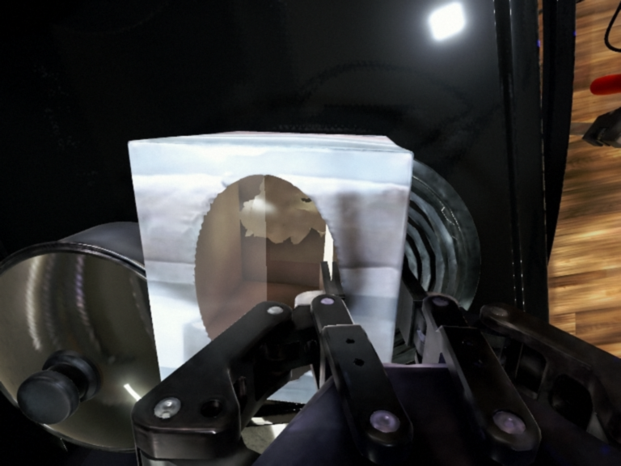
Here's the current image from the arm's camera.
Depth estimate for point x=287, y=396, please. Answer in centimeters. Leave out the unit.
16.7
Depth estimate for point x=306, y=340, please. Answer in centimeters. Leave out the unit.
12.0
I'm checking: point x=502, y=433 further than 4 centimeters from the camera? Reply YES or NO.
YES
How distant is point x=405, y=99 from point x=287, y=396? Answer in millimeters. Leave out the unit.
245
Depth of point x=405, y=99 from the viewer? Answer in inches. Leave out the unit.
11.7
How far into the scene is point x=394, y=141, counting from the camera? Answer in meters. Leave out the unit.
0.307
